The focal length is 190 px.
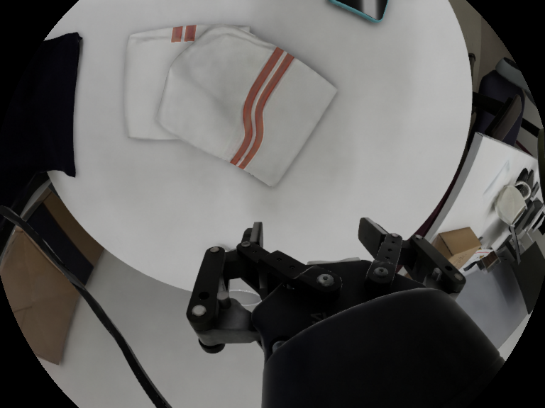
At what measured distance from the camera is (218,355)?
58.7 centimetres

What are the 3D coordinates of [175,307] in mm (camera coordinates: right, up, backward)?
(-453, -483, -740)

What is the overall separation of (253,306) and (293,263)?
2.622 feet

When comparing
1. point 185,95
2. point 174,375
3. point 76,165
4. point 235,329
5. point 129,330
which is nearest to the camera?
point 235,329

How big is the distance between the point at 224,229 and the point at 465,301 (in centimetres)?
120.6

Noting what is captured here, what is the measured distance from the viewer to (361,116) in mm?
216

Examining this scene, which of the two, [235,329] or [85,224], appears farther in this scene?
[85,224]

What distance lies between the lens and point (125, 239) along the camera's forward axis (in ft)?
1.204

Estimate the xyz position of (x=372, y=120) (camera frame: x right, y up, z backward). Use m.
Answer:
(0.132, 0.112, -0.218)

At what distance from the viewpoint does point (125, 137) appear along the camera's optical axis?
21.7 cm

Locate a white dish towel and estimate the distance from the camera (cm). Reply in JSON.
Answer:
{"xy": [235, 74], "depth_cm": 15.4}

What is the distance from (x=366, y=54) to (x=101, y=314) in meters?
0.317

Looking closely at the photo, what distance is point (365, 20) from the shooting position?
0.132 metres

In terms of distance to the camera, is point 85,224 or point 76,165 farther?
point 85,224

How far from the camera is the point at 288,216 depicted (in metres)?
0.327

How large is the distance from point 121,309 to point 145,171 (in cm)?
93.6

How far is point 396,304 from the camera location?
3.4cm

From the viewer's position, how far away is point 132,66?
0.149 m
